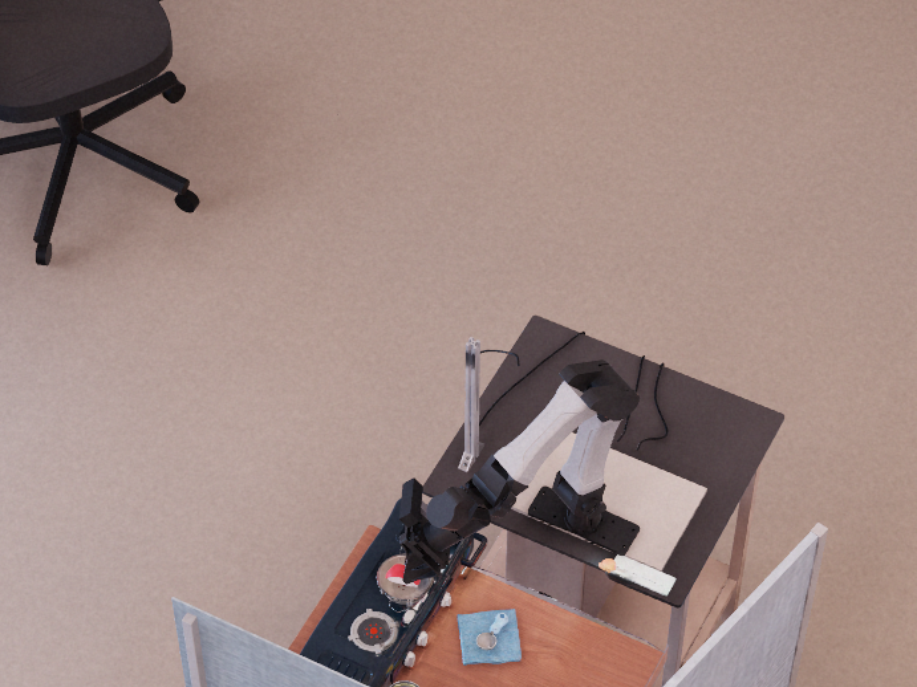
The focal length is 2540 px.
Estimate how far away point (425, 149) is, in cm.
617.9
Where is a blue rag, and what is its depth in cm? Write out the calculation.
Position in the image: (466, 622)
Endpoints: (460, 641), (518, 634)
Size in pixels = √((518 - 460)² + (641 - 634)²) = 58 px
Real size ≈ 10.4 cm
Distance = focal length × real size / size in pixels = 2540 × 10.4 / 58 = 455.4 cm
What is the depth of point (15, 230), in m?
6.04
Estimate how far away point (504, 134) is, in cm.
620.5
